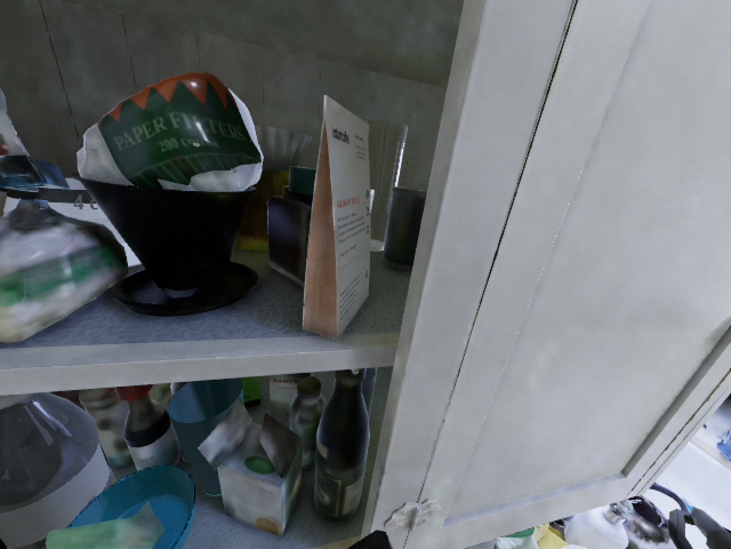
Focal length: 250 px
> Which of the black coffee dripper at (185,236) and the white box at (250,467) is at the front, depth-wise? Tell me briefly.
The black coffee dripper, I think.
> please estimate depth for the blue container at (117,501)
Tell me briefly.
Somewhere near 30.6 centimeters.
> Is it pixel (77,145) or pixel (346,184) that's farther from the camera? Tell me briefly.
Probably pixel (77,145).
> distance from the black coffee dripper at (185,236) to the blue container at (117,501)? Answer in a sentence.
I get 36.0 centimeters.
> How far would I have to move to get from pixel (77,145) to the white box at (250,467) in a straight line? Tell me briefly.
Roughly 47.8 centimeters.
